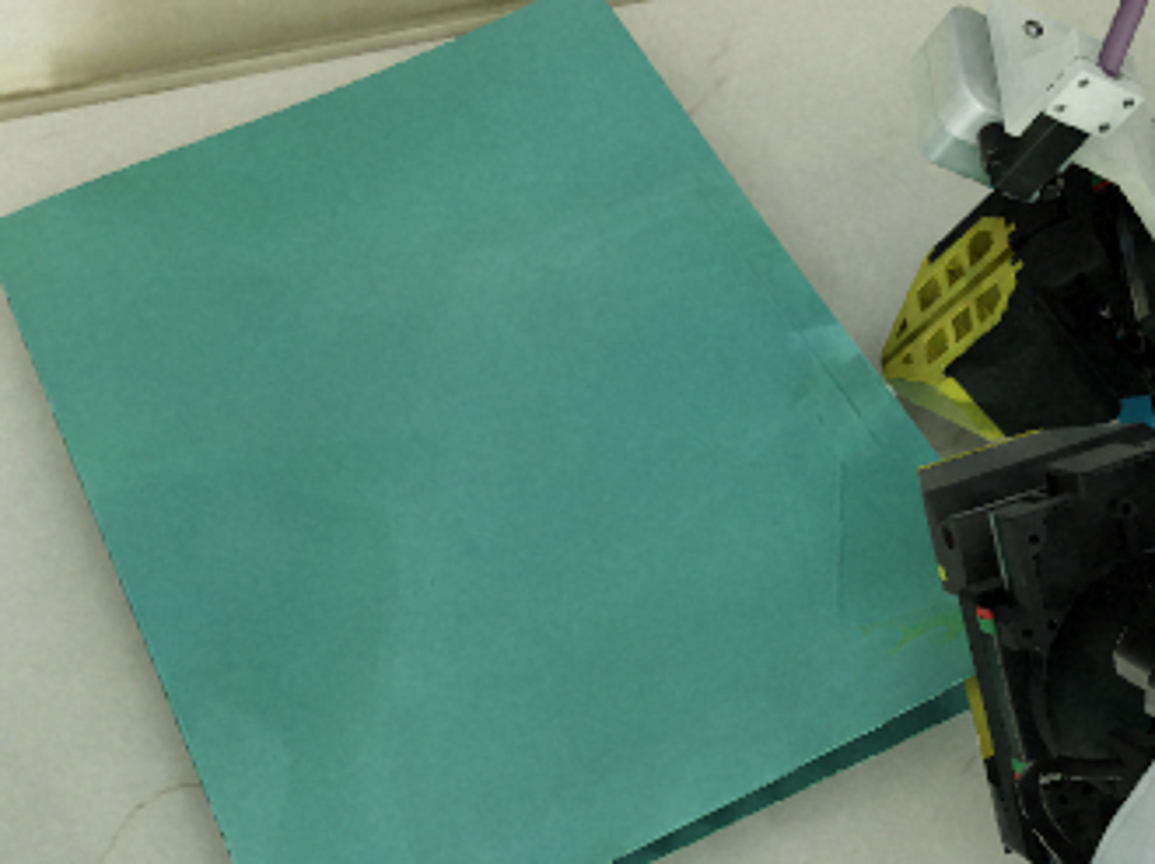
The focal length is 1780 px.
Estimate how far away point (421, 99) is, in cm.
63.4
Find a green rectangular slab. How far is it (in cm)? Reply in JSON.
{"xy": [439, 425], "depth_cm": 56.3}
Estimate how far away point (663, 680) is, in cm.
51.4
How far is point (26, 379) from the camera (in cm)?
61.5
